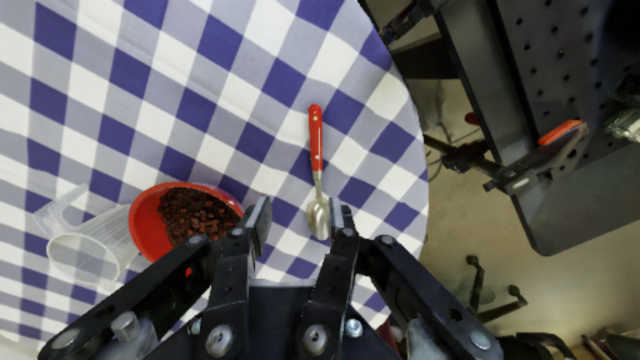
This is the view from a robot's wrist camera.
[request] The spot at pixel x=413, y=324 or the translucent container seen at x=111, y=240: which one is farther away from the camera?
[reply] the translucent container seen at x=111, y=240
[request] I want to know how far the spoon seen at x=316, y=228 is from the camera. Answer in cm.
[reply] 34.0 cm
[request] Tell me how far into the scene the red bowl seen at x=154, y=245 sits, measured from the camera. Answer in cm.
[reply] 32.2 cm
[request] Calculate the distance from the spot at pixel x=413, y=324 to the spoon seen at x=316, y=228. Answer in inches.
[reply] 10.4 in
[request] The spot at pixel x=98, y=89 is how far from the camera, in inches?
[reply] 10.9 in
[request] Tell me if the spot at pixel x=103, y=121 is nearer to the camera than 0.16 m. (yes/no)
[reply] no
